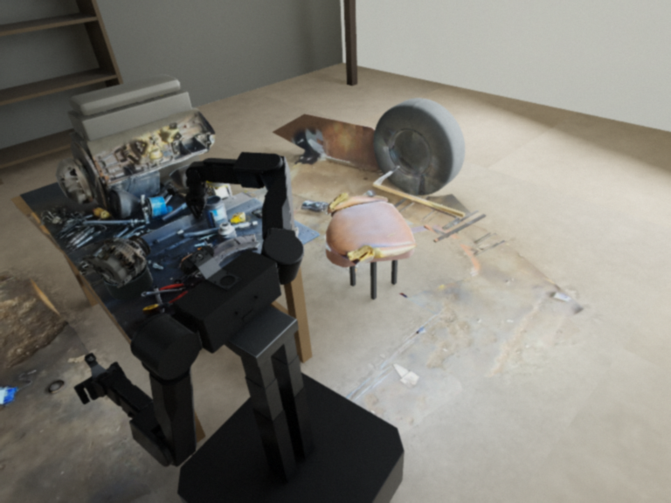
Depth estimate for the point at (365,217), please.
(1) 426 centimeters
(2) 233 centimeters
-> (2)
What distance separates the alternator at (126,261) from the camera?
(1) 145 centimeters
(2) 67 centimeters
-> (1)
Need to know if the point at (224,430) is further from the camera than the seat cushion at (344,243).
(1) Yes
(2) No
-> (2)
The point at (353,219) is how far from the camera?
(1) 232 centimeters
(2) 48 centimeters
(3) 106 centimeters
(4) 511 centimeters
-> (1)
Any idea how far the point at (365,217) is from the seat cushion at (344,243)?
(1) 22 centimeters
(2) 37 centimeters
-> (1)
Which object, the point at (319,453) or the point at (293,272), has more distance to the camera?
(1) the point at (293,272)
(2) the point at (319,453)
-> (2)
